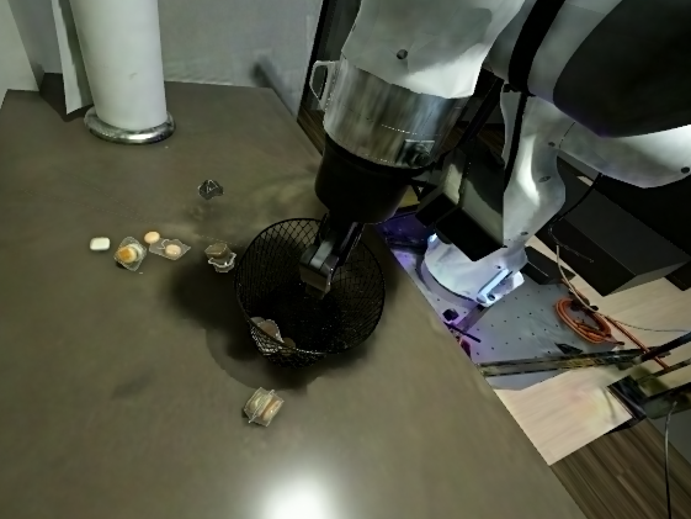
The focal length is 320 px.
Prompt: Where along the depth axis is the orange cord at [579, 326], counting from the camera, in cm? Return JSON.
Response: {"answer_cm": 75.3}

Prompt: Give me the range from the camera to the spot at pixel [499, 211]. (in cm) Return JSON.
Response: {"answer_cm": 23.3}

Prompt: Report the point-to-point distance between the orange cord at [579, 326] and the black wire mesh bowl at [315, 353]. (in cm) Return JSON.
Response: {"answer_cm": 66.8}

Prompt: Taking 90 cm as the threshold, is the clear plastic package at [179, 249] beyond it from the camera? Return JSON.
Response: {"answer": false}

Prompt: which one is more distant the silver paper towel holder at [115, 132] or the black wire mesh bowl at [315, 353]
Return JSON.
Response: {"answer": "silver paper towel holder"}

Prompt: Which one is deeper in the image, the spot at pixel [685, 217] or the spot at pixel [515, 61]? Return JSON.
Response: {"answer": "spot at pixel [685, 217]"}

